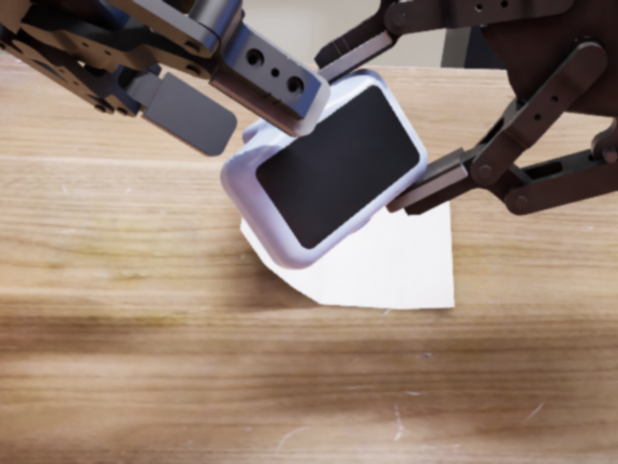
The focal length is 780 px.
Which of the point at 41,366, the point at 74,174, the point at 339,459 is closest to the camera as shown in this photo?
the point at 339,459

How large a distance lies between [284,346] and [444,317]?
0.093m

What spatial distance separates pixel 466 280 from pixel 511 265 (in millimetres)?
31

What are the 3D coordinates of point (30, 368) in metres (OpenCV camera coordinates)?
(-0.149, 0.073, 0.425)

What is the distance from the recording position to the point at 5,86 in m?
0.574

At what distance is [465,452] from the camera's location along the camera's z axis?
39.3 centimetres

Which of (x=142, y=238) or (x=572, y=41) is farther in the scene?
(x=142, y=238)

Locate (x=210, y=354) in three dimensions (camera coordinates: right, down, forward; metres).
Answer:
(-0.053, 0.067, 0.430)

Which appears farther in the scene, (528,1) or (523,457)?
(523,457)

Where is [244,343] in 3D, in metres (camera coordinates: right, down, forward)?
(-0.036, 0.061, 0.435)

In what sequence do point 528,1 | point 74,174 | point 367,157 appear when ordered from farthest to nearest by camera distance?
point 74,174
point 367,157
point 528,1

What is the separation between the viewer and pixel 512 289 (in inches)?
18.04

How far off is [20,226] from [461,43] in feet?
1.874

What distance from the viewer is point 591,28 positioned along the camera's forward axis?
0.925 ft

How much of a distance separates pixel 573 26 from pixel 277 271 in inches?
8.29

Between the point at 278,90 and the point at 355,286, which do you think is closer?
the point at 278,90

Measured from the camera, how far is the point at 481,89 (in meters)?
0.575

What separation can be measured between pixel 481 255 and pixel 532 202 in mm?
166

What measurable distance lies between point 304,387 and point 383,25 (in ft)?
0.661

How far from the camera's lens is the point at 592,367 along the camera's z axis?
424mm

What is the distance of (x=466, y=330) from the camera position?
44.0cm

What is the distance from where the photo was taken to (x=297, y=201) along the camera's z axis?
29.2 centimetres

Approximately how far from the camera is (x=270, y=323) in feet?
1.454
